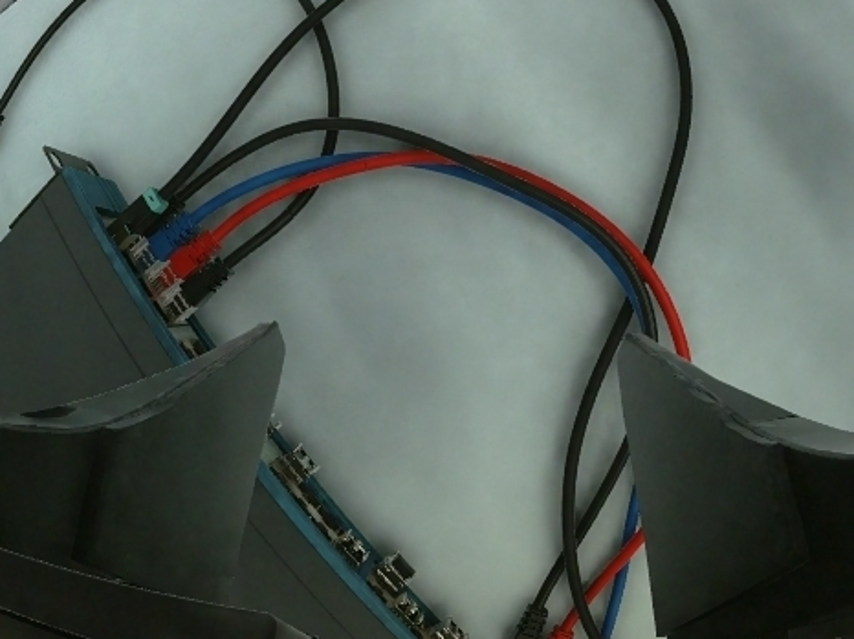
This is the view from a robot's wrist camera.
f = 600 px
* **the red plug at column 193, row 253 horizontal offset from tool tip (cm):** 12.0 to the left
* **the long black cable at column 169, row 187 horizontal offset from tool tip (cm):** 12.8 to the left
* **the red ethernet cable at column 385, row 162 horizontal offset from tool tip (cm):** 3.0 to the left
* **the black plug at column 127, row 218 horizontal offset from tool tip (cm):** 14.6 to the left
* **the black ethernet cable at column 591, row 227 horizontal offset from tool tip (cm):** 5.7 to the right
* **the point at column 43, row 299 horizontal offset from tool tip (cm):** 19.2 to the left
